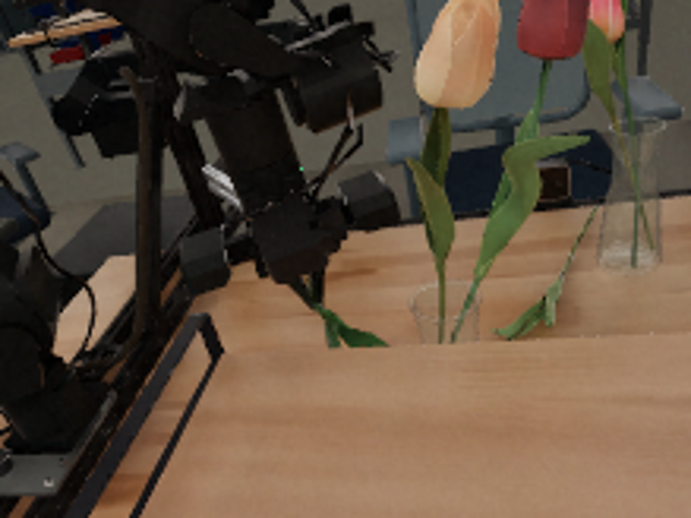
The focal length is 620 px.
sensor-to-peach tulip flower located at 443,58 distance: 250 millimeters
measured depth of the clear vase located at 623,219: 577 millimeters
direct distance pixel 105,339–the peach tulip flower located at 443,58: 539 millimeters
pixel 70,421 depth value: 510 millimeters
dist pixel 70,421 to the clear vase located at 623,219: 521 millimeters
